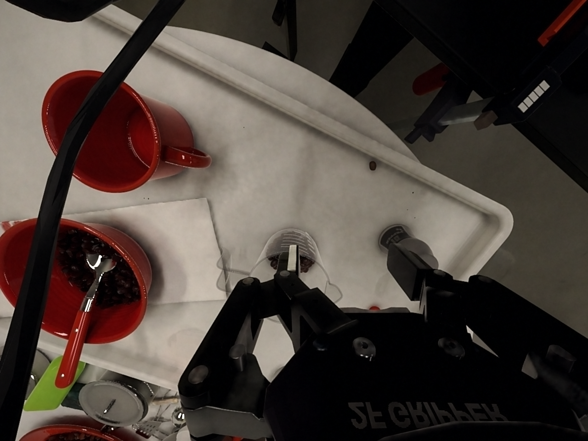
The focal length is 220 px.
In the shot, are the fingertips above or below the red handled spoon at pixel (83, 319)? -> Above.
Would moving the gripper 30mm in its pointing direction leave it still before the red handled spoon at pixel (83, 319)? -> Yes.
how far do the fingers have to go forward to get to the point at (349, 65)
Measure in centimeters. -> 36.9cm.
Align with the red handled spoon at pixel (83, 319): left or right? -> Left.
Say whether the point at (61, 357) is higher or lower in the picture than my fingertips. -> Lower.
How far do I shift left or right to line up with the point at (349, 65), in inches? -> Right: 2.7in.
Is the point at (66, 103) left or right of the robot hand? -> Left.
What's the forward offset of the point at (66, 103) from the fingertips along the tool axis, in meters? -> 0.042m.
